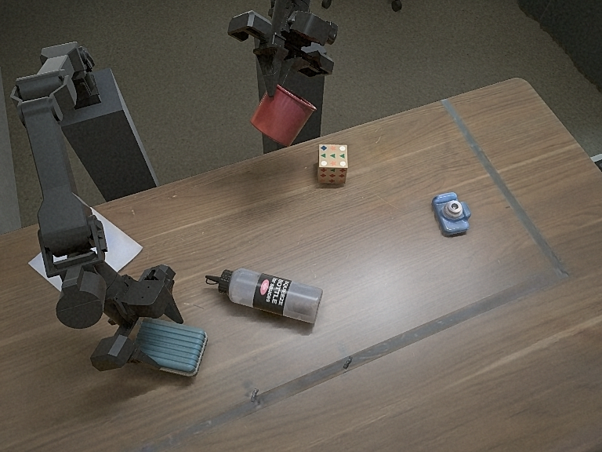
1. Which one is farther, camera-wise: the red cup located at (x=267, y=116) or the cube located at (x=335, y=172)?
cube
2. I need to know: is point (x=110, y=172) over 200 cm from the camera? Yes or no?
No.
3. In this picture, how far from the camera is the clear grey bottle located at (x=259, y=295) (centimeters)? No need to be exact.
84
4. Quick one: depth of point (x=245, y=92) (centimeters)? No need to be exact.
230
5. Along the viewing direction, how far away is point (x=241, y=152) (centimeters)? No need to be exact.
213
